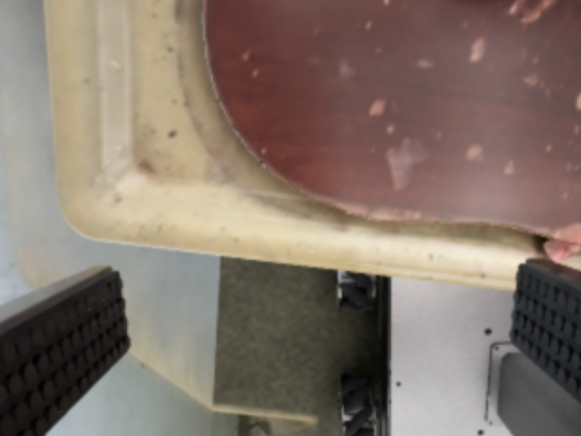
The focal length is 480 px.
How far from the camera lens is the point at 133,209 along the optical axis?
10.68 inches

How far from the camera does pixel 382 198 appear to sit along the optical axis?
25.0 cm

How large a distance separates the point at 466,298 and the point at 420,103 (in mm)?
692

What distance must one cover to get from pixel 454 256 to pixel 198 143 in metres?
0.155

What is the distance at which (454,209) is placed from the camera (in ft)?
0.817

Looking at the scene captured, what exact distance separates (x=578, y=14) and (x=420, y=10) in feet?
0.238

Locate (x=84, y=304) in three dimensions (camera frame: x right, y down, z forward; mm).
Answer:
(-40, 18, 94)

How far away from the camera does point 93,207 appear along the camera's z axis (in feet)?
0.893

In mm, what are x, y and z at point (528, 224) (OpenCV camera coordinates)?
(125, 6, 248)

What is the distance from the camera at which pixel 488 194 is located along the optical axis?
24.7 cm

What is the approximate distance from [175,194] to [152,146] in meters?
0.028

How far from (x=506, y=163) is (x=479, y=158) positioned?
0.014 m

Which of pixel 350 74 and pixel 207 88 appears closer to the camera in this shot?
pixel 350 74

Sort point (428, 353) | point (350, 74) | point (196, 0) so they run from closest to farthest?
point (350, 74)
point (196, 0)
point (428, 353)

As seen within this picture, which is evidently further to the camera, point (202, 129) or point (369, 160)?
point (202, 129)

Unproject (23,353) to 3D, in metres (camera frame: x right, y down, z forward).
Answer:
(-0.041, 0.022, 0.072)

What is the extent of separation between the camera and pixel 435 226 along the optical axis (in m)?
0.269

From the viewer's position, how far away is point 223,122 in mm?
272

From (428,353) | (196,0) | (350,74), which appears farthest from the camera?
(428,353)

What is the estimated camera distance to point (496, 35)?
0.240 m

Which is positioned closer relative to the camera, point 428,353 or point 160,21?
point 160,21

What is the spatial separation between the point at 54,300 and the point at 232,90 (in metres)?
0.177

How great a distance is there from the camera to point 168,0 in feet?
0.875
